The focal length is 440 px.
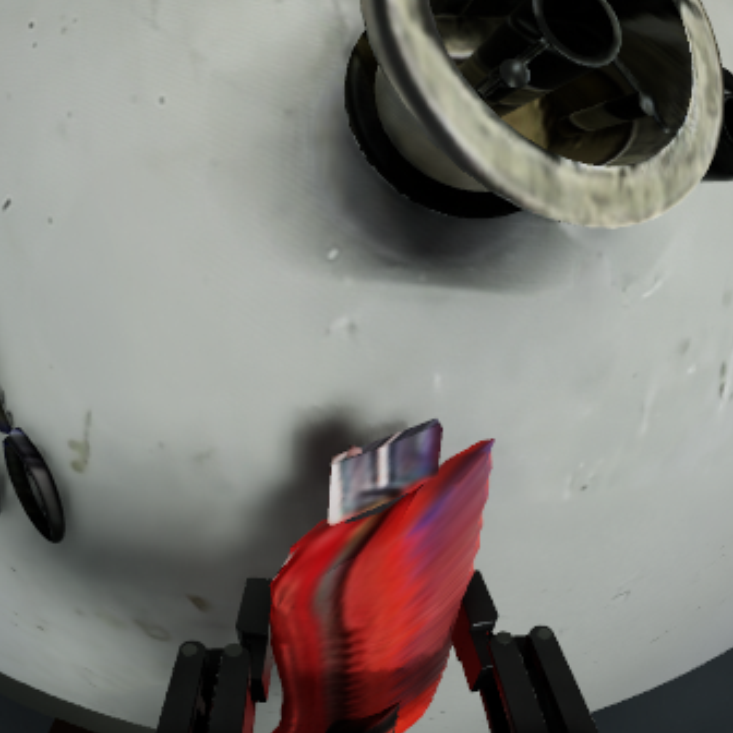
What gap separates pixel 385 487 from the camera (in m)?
0.083

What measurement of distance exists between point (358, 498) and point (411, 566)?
18 mm

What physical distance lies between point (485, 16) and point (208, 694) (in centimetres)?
19.6

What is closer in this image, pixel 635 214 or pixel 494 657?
pixel 635 214

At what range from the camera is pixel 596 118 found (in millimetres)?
72

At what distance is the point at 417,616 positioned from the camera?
0.090 m

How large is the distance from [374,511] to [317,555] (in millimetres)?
14

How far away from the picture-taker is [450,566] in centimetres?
9.1

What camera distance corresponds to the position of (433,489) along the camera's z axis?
8.2 cm

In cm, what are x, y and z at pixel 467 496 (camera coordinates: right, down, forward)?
(2.1, 2.7, 8.7)

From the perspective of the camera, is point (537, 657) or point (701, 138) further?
point (537, 657)

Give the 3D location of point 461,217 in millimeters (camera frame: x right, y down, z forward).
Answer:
(29, -43, 121)

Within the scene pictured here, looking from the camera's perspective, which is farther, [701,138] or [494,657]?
[494,657]

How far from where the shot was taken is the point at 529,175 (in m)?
0.060

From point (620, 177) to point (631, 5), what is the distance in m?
0.048

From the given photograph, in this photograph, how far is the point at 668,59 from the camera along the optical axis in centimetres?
6.0

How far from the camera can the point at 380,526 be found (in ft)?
0.267
